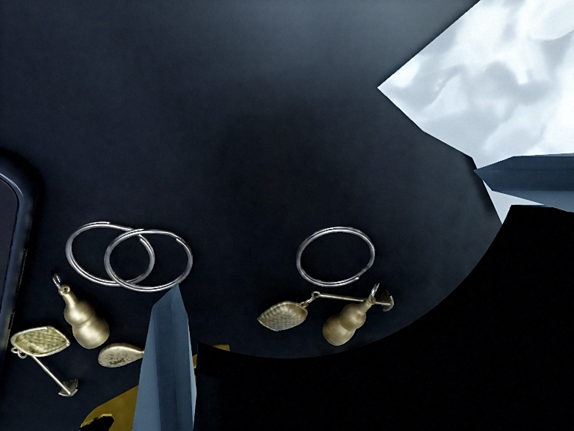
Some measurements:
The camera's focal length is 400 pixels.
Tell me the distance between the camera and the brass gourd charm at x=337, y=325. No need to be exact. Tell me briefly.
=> Roughly 0.15 meters from the viewpoint.
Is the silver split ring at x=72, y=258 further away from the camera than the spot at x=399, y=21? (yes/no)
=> yes
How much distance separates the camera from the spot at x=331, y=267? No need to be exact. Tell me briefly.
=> That's 0.15 meters.
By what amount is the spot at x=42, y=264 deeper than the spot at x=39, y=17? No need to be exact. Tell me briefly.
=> The spot at x=42, y=264 sits 0.04 meters further back.
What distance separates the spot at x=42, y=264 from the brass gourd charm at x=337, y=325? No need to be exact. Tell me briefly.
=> About 0.11 meters.
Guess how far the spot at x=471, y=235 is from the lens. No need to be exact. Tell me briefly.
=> Looks like 0.14 meters.
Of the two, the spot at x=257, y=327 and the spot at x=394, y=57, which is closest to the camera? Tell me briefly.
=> the spot at x=394, y=57
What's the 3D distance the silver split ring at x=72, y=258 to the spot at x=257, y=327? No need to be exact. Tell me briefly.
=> 0.07 meters
